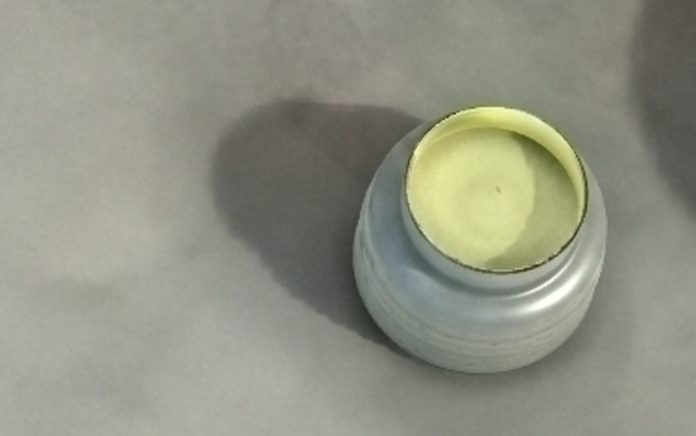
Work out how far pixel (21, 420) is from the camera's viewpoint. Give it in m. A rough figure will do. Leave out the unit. 1.3
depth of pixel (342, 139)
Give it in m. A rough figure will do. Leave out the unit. 1.3
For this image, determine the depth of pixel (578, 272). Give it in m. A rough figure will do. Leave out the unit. 1.3
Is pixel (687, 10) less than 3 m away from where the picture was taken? yes
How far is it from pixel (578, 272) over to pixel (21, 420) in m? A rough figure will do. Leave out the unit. 0.2
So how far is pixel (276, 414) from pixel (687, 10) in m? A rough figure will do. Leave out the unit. 0.2
